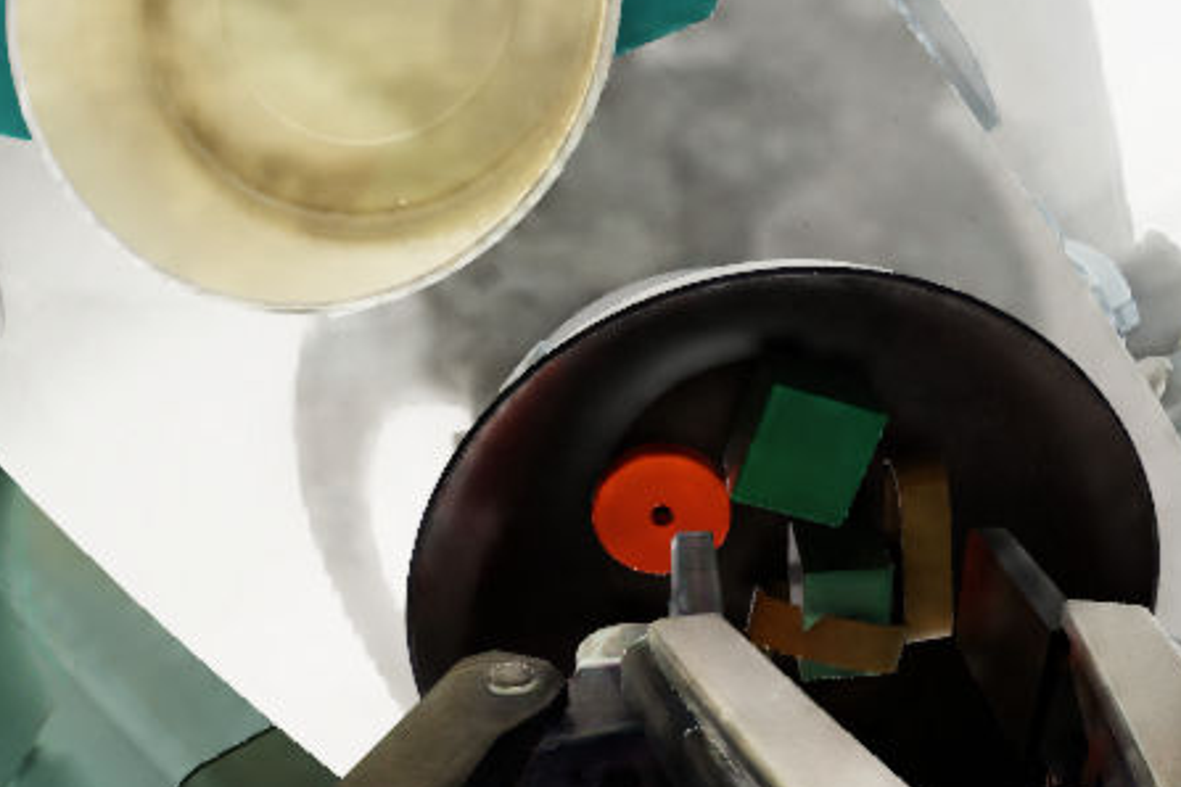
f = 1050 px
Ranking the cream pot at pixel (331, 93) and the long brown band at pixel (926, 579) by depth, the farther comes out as the long brown band.
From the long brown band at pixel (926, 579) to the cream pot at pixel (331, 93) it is 8 inches.
